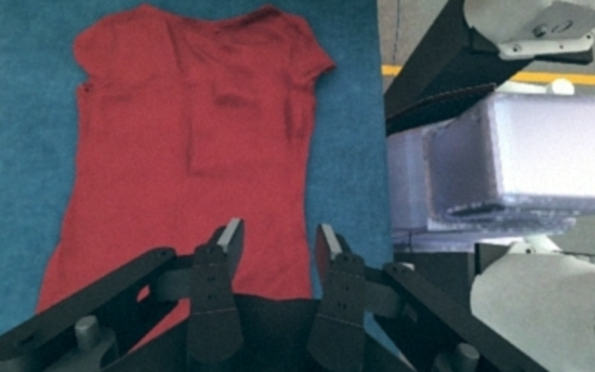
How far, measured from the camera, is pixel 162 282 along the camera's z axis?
0.098m

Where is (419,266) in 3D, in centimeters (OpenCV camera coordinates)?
(24.1, 16.4, 54.9)

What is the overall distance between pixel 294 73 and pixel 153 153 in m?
0.263

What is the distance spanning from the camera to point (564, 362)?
0.989 feet

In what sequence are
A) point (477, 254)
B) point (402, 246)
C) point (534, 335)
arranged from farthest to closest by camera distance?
1. point (402, 246)
2. point (477, 254)
3. point (534, 335)

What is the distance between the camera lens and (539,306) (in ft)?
1.043

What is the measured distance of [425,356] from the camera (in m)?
0.086

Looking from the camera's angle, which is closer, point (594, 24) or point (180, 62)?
point (180, 62)

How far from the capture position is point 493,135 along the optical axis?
1.565ft

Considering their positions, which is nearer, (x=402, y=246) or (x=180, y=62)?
(x=180, y=62)

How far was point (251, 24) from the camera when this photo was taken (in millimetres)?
482

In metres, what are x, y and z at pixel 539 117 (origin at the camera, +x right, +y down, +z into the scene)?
(0.388, -0.108, 0.478)

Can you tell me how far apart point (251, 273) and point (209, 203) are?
124 millimetres

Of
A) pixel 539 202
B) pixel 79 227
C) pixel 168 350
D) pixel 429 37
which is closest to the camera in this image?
pixel 168 350

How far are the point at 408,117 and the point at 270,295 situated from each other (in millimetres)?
610

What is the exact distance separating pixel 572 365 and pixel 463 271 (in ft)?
0.477

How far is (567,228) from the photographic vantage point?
1.846 ft

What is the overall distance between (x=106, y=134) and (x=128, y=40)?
16.9 centimetres

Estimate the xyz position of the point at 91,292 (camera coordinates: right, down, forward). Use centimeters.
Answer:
(-6.4, 3.3, 7.4)

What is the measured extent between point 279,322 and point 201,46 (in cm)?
50.3

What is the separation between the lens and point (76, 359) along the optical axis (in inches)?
2.37

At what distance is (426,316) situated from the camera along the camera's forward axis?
0.086 m

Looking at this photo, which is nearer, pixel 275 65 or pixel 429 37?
pixel 275 65
